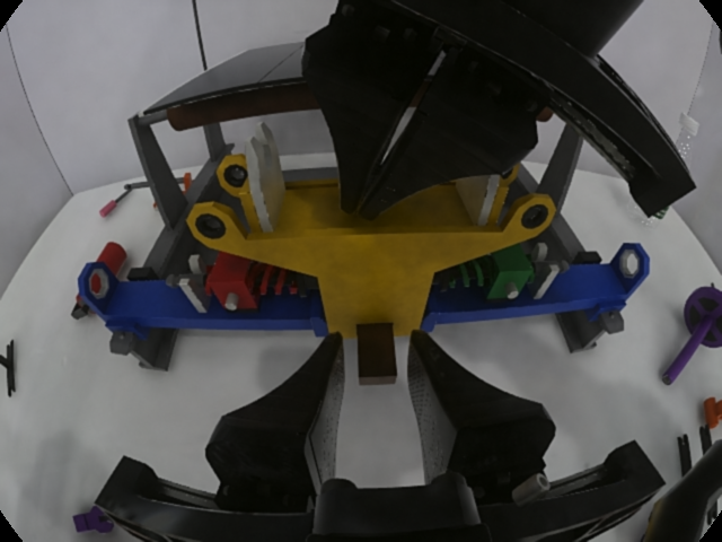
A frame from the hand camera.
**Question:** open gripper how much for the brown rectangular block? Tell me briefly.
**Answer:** Maybe 1.8 cm.

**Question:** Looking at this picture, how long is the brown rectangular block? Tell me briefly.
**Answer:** About 3.0 cm.

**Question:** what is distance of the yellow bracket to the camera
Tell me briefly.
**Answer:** Around 11.3 cm.

